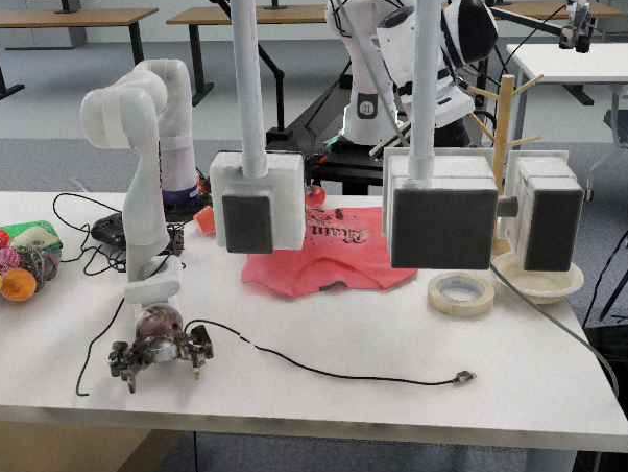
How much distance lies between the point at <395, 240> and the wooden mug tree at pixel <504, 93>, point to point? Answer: 599 millimetres
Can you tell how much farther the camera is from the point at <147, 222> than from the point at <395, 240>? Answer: 373 millimetres
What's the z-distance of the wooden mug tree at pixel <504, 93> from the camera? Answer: 1127 millimetres
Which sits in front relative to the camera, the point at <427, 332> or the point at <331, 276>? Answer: the point at <427, 332>
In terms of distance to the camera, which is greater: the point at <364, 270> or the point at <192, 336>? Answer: the point at <364, 270>
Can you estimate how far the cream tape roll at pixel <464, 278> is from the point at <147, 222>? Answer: 574 millimetres
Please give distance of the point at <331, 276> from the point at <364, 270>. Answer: 66 millimetres
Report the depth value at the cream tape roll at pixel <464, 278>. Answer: 1123 millimetres
